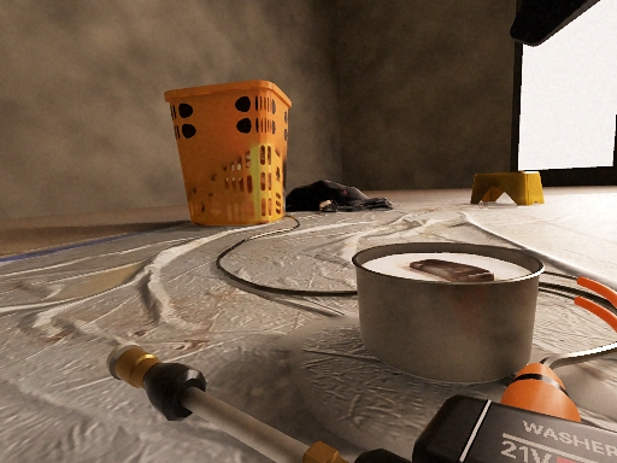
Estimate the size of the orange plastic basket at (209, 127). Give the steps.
Real span ≈ 42.1 cm
Edges: (225, 83), (242, 225)
Apparent span = √((242 - 225)² + (225 - 83)²) = 143 px
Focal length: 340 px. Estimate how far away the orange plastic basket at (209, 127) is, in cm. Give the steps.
Distance = focal length · real span / apparent span = 340 · 42.1 / 143 = 100.1 cm
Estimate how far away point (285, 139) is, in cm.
121.9
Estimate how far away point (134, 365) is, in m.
0.179
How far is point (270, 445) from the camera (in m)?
0.124
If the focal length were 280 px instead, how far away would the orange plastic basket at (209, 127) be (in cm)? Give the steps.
Distance = focal length · real span / apparent span = 280 · 42.1 / 143 = 82.4 cm
